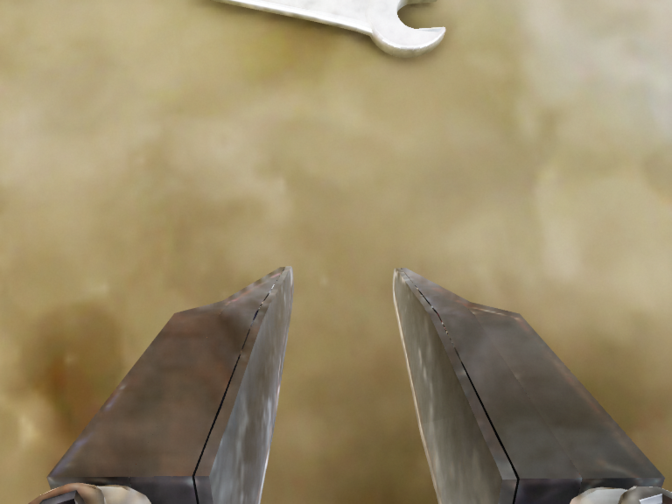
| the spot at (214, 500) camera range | 32 millimeters. |
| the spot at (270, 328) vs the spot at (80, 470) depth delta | 28 millimeters. |
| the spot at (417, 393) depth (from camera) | 63 millimeters. |
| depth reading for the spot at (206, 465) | 31 millimeters. |
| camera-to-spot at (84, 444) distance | 33 millimeters. |
